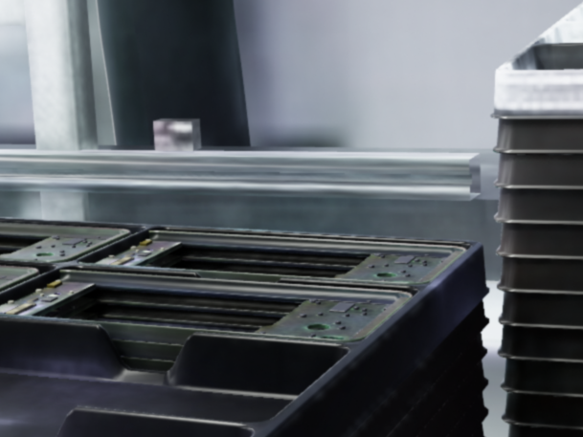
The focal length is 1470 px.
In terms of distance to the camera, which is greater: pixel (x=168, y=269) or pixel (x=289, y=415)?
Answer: pixel (x=168, y=269)
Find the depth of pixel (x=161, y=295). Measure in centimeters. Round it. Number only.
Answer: 65
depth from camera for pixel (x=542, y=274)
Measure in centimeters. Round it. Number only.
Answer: 73
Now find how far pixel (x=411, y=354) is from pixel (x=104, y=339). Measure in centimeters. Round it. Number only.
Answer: 12
